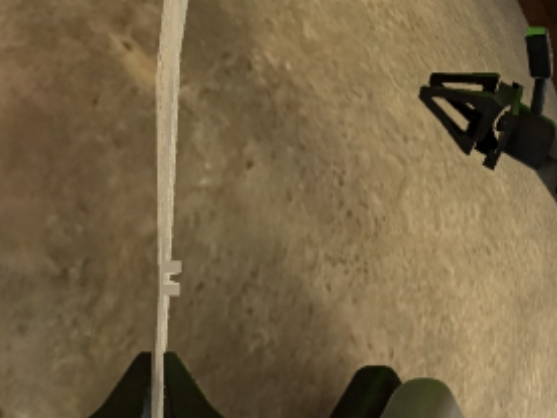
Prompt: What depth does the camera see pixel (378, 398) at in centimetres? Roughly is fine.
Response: 53

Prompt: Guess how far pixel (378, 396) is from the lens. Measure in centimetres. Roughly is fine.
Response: 54

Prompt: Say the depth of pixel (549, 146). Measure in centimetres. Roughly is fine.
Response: 41

